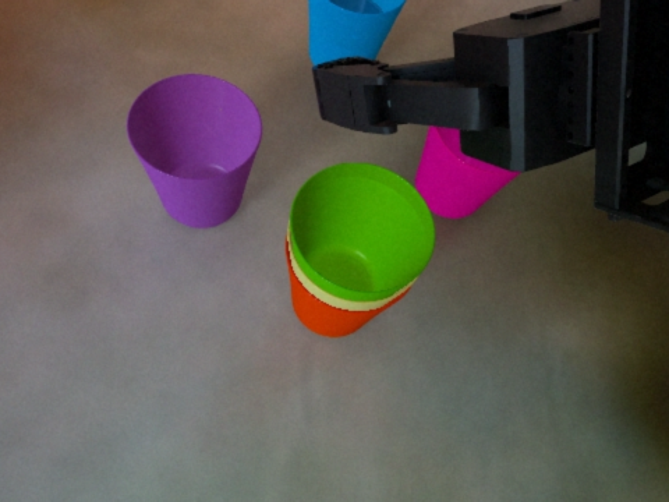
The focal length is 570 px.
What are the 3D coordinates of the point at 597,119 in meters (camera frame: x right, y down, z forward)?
(0.100, -0.050, 0.213)

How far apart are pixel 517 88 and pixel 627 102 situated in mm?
40

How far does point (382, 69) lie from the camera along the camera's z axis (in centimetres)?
27.1

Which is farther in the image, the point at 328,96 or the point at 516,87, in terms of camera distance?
the point at 328,96

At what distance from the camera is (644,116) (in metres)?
0.222

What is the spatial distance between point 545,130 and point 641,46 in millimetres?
44

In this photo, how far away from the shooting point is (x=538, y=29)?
0.216 metres

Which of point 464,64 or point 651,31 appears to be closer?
point 651,31

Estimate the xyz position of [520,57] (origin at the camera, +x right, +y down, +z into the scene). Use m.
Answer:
(0.070, -0.073, 0.213)

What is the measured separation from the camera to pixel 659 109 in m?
0.224

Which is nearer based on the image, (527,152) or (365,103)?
(527,152)

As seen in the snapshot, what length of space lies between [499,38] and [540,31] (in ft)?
0.049

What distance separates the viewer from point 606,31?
0.642ft

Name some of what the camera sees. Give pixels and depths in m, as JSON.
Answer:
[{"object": "purple plastic cup", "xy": [188, 176], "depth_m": 0.428}, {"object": "yellow plastic cup", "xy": [314, 289], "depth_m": 0.305}, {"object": "green plastic cup", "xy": [354, 208], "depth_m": 0.355}, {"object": "orange plastic cup", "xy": [321, 317], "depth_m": 0.342}]

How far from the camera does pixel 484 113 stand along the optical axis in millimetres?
231

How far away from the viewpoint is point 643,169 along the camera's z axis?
0.764 ft

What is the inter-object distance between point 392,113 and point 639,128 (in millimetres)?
103

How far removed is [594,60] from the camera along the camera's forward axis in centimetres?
20.4
